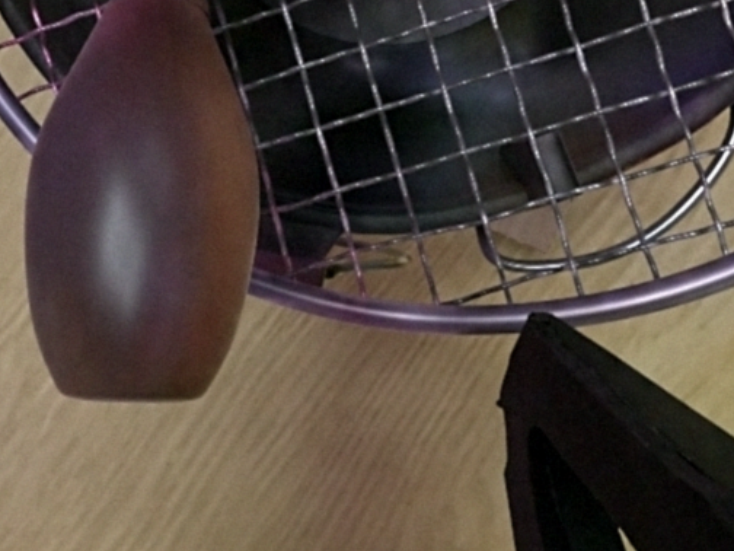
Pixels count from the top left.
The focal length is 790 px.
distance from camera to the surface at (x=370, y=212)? 7.8 inches.
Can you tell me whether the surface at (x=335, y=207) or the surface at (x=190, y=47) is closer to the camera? The surface at (x=190, y=47).
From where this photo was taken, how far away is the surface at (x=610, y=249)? 8.4 inches.
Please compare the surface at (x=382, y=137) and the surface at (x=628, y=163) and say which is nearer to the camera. The surface at (x=628, y=163).
